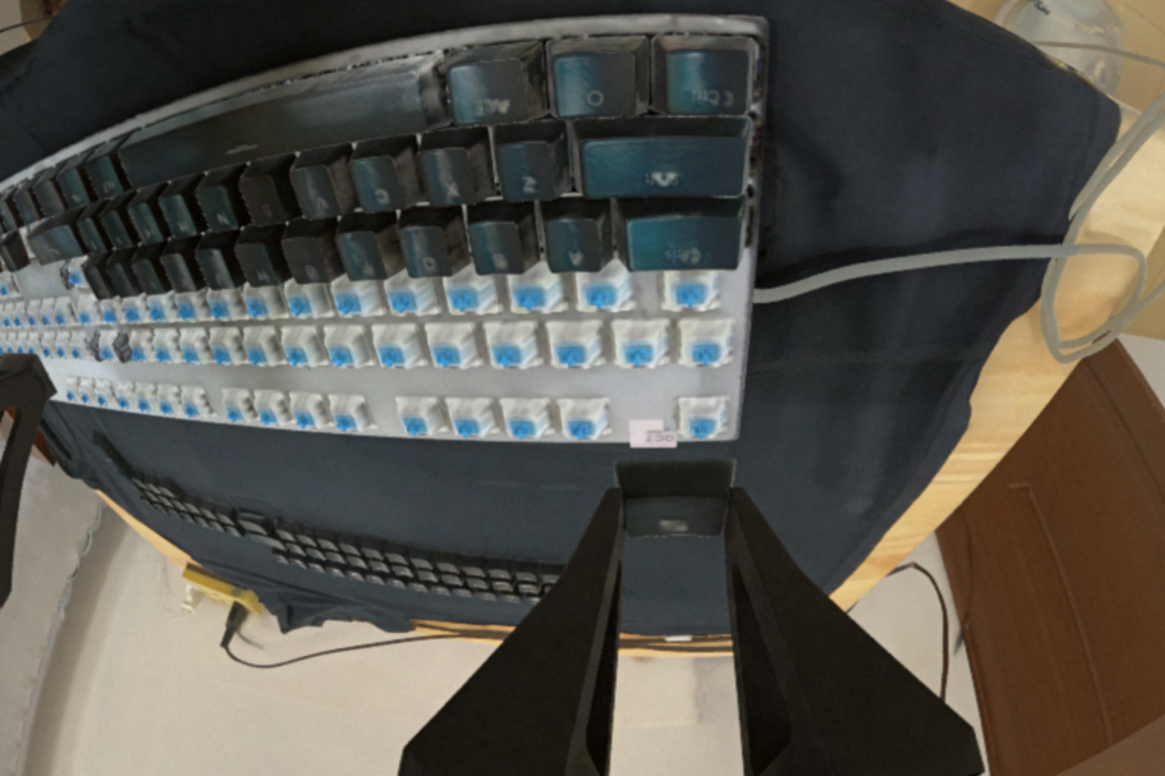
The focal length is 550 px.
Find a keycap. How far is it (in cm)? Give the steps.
Location: (568, 222)
Opposite edges: (574, 195), (578, 272)
Span in pixels = sqrt((578 - 574)^2 + (272 - 195)^2) = 77 px
Physical span: about 1.9 cm
Distance = focal length * physical span / span in pixels = 550 * 1.9 / 77 = 13.6 cm
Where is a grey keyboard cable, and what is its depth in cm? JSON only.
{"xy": [1133, 143], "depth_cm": 12.5}
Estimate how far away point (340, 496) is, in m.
0.278
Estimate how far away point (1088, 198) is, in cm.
14.4
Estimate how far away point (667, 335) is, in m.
0.159
